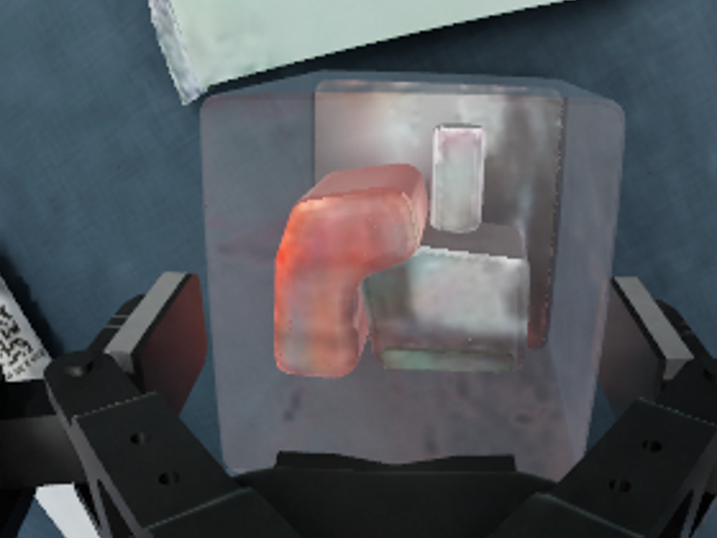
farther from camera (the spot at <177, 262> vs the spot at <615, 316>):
the spot at <177, 262>
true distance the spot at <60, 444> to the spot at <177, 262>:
14.8 centimeters
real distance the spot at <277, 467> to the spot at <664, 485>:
4.7 centimeters
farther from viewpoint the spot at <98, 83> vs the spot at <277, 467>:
the spot at <98, 83>
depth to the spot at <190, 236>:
24.4 centimeters
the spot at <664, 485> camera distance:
7.1 centimeters
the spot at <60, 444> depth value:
10.4 centimeters
